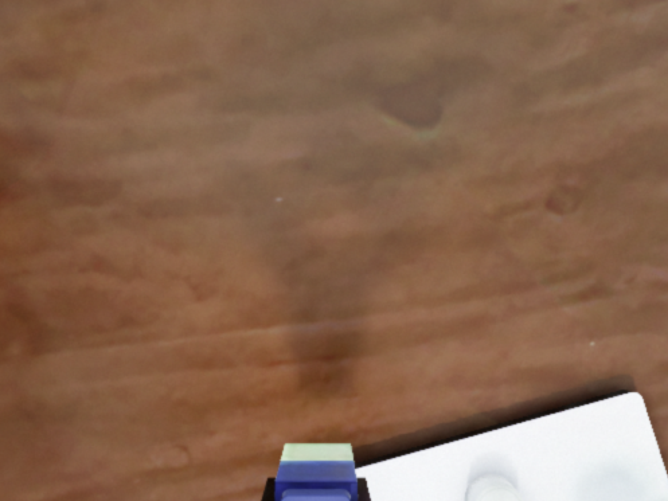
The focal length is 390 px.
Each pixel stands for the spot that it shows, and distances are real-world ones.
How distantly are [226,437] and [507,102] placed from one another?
261 mm

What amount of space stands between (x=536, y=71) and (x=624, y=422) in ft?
0.700

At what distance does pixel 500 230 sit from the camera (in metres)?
0.240

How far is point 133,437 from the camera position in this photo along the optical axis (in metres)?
0.214

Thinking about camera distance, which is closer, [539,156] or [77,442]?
[77,442]

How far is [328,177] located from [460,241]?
8.8cm

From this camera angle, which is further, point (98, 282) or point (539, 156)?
point (539, 156)

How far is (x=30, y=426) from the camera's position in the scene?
212 millimetres

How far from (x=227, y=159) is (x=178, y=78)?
60 millimetres

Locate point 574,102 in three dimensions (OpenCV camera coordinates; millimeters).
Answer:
(149, -91, 253)

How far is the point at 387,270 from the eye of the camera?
0.765 ft

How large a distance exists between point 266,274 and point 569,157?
198 mm

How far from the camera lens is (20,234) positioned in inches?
8.88

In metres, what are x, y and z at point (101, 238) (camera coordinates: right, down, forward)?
(-0.138, -0.007, 0.227)

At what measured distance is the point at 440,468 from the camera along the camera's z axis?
21.3 centimetres

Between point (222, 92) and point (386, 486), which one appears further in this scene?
point (222, 92)

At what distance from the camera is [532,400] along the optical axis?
227 mm

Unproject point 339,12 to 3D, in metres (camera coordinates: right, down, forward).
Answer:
(0.003, -0.149, 0.253)

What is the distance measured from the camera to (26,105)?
23.6 cm

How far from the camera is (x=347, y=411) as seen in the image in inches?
8.71

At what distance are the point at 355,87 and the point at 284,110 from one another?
0.046 m
